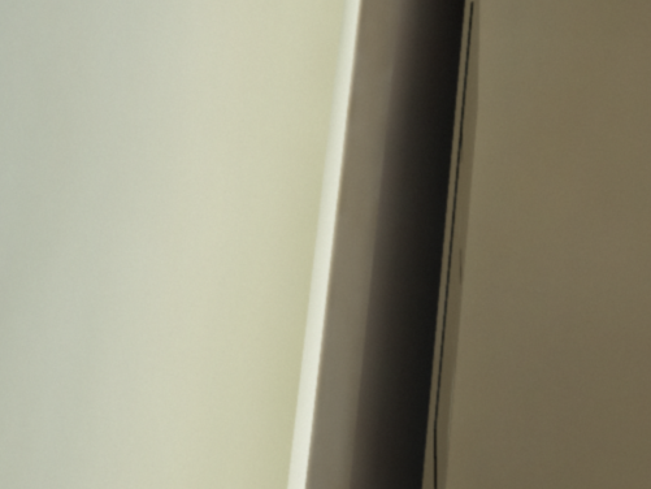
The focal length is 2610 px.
Q: what is distance of the point at <117, 190> to the camera
A: Looks like 10.3 inches.
Q: What's the distance from my viewpoint to the point at <478, 471>?
A: 18.3 inches, roughly.
Q: Find the depth of the point at <42, 39>.
A: Somewhere near 10.1 inches.
Q: Guess how far the point at <22, 412> is from the lens.
A: Its depth is about 9.6 inches.
Q: How far into the scene is the point at <417, 293>, counting from the camera?
A: Around 13.5 inches.
Q: Please report the distance between the lens and the point at <390, 200>.
A: It's about 13.8 inches away.
Q: Find the distance between the point at <11, 135> and the camera.
A: I'd estimate 9.9 inches.
